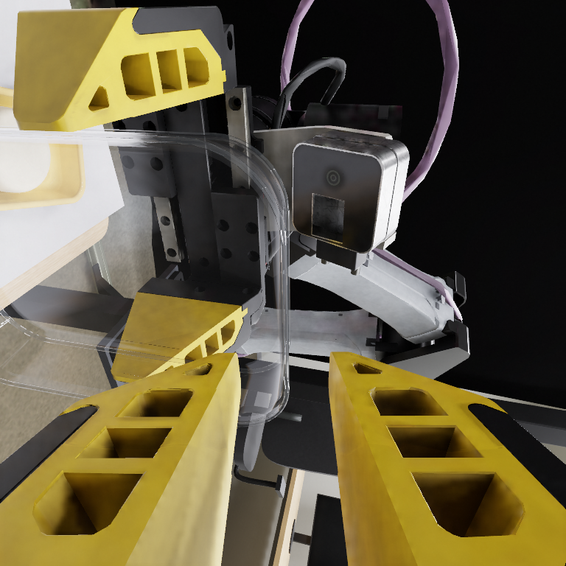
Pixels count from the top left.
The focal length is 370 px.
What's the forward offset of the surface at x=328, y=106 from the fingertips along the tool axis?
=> 18.7 centimetres
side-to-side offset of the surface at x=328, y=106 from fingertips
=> 2.5 centimetres to the right
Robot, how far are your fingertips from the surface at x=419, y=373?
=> 37.7 centimetres
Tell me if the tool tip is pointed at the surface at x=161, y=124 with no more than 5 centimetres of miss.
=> No
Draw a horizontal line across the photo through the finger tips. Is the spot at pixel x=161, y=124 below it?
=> No
